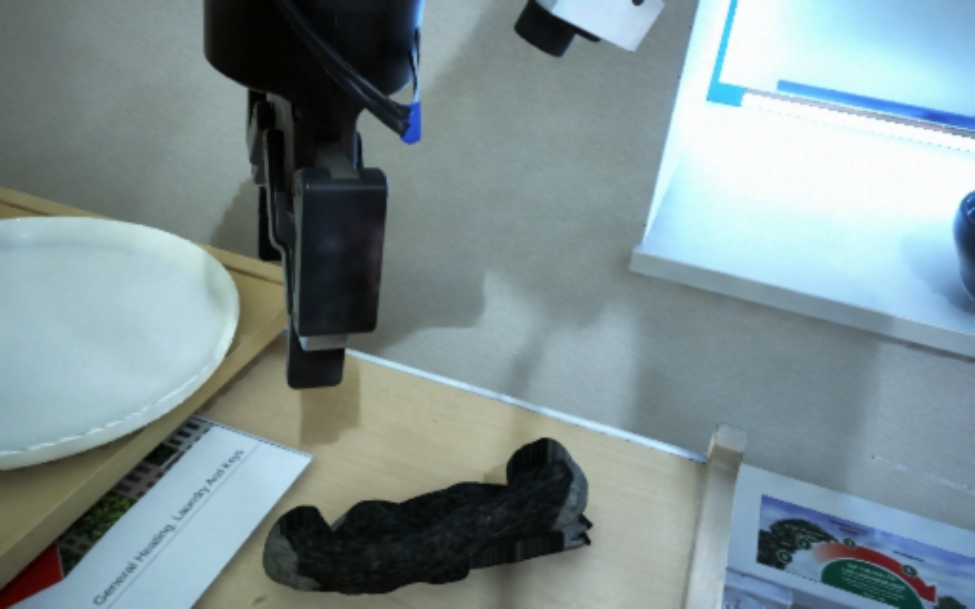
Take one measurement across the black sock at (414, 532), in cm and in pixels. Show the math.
Physical span ≈ 16.2 cm
Endpoints: (267, 572), (588, 485)
Span in the image = √((588 − 267)² + (572 − 485)²) = 333 px
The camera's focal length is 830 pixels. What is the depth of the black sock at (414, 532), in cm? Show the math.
Depth = focal length × physical span ÷ span in the image = 830 × 16.2 ÷ 333 = 40.4 cm
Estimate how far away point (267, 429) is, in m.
0.527
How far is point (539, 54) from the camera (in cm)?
58.6
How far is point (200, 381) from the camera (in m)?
0.482
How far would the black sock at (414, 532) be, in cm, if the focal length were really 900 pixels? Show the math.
Depth = focal length × physical span ÷ span in the image = 900 × 16.2 ÷ 333 = 43.8 cm
